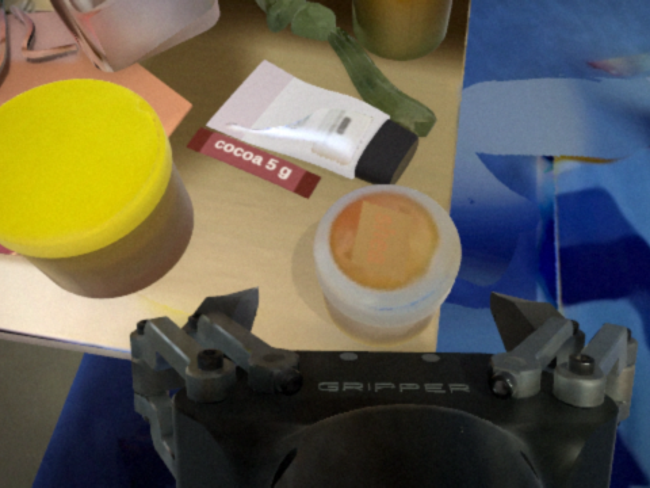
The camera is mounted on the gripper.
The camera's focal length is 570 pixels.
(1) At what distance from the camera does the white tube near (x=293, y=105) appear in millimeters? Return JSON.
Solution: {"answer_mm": 372}
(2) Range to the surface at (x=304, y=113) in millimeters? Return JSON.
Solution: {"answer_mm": 361}
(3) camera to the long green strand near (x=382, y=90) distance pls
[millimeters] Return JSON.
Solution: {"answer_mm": 372}
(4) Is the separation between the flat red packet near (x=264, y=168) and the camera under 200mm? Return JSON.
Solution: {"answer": false}
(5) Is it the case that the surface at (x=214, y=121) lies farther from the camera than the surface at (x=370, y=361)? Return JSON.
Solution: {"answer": true}
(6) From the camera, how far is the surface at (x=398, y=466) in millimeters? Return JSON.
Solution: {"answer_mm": 76}
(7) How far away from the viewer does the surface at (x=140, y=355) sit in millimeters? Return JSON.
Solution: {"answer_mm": 156}
